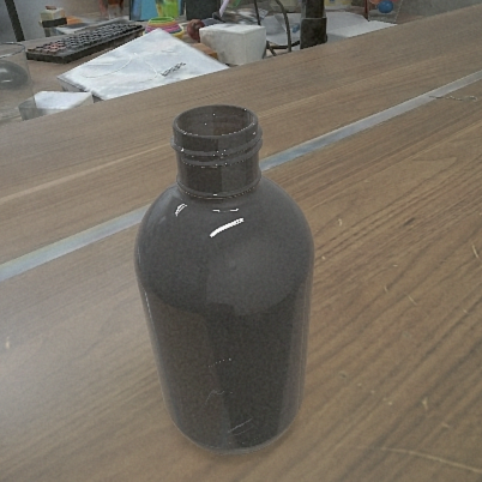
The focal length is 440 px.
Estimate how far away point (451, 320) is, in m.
0.242
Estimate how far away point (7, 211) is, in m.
0.354
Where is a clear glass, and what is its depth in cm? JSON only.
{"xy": [383, 10], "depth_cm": 110.6}
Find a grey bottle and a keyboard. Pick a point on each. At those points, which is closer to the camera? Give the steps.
Grey bottle: at (205, 270), depth ≈ 12.5 cm
Keyboard: at (118, 35), depth ≈ 106.7 cm
Depths: 12.5 < 106.7
Closer to the camera: grey bottle
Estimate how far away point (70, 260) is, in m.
0.300
